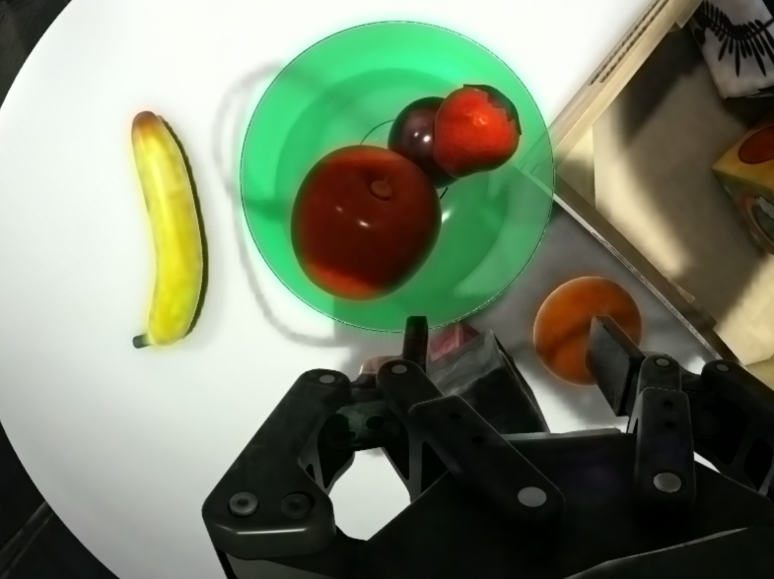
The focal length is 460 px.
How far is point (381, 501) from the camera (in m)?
0.373
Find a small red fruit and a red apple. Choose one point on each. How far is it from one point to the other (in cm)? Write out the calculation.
Small red fruit: pixel (487, 143), depth ≈ 19.8 cm
Red apple: pixel (357, 217), depth ≈ 19.1 cm
Offset across the image ≈ 6.6 cm
Depth offset = 19.8 - 19.1 = 0.7 cm
Total distance = sqrt(offset across the image^2 + depth offset^2) = sqrt(6.6^2 + 0.7^2) = 6.6 cm
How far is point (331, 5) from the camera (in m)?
0.257
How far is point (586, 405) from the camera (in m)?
0.338
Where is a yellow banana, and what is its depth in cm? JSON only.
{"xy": [181, 291], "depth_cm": 28.3}
